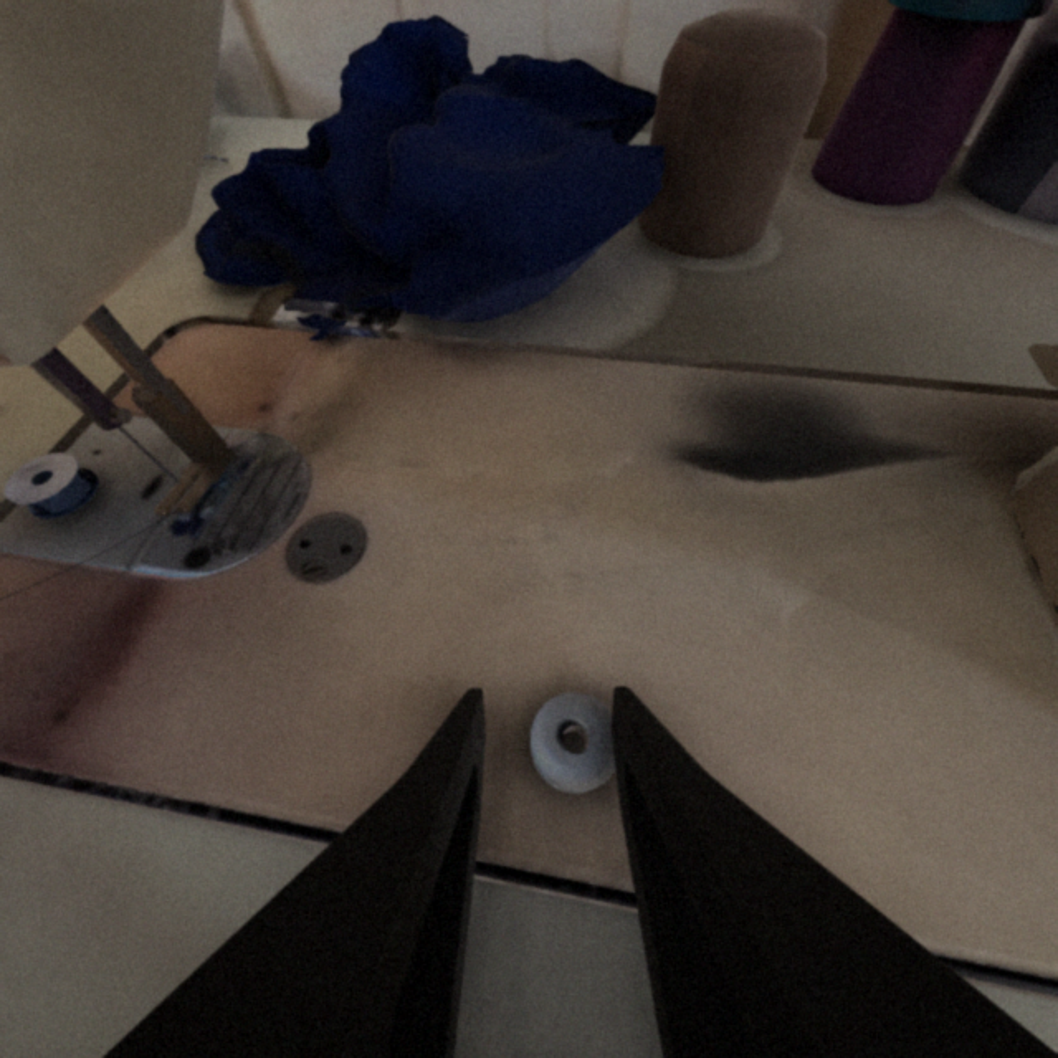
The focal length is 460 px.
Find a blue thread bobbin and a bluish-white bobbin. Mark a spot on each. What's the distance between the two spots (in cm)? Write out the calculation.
Blue thread bobbin: at (65, 480), depth ≈ 14.8 cm
Bluish-white bobbin: at (562, 764), depth ≈ 10.3 cm
Offset across the image ≈ 17.2 cm
Depth offset = 14.8 − 10.3 = 4.5 cm
Total distance = √(offset across the image² + depth offset²) = √(17.2² + 4.5²) = 17.8 cm
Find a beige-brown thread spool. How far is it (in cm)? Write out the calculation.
Pixel: (744, 154)
Edge pixels: (656, 104), (794, 158)
Span in pixels = √((794 − 656)² + (158 − 104)²) = 148 px
Physical span ≈ 6.4 cm
Distance from the camera = focal length × physical span / span in pixels = 460 × 6.4 / 148 = 19.9 cm
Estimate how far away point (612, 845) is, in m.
0.104
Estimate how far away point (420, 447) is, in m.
0.168
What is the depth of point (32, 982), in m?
0.092
